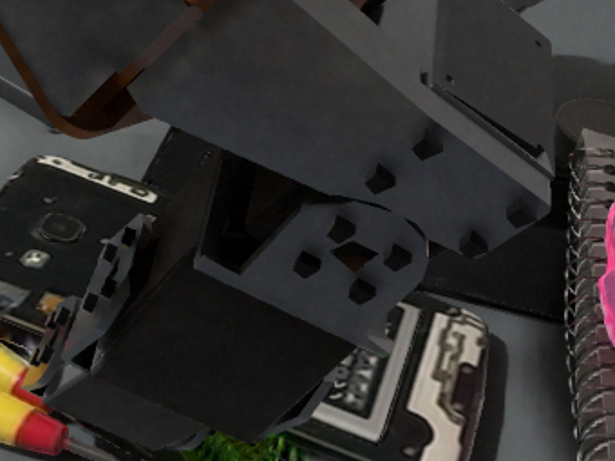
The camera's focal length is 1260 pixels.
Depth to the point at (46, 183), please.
Its depth is about 37.4 cm.
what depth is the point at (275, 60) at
Close to 15.8 cm.
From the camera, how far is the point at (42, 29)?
Around 17.4 cm.
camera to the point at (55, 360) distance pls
Maybe 25.3 cm.
